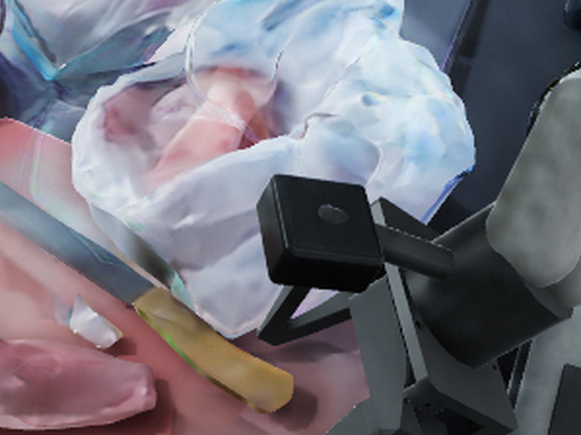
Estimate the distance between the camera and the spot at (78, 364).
631 millimetres
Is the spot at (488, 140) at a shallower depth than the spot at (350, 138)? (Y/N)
N
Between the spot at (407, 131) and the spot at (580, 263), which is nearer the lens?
the spot at (580, 263)
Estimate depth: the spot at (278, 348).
663 millimetres
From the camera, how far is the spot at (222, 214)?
660 millimetres
